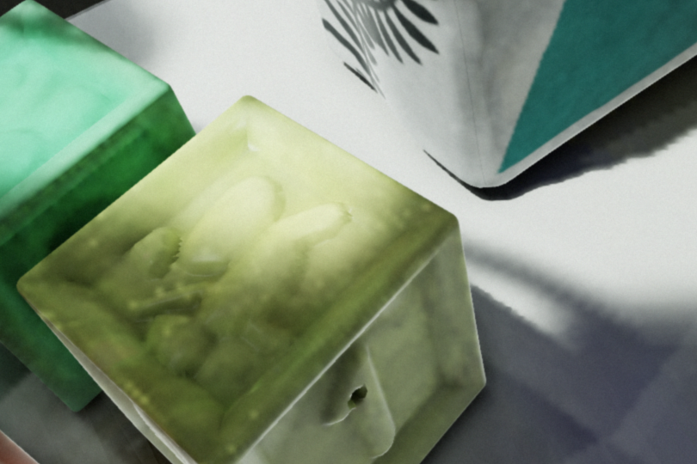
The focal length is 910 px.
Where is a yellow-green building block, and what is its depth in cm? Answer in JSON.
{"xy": [307, 279], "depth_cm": 14.2}
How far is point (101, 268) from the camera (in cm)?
15.0
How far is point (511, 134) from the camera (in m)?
0.20
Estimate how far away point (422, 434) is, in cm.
16.9
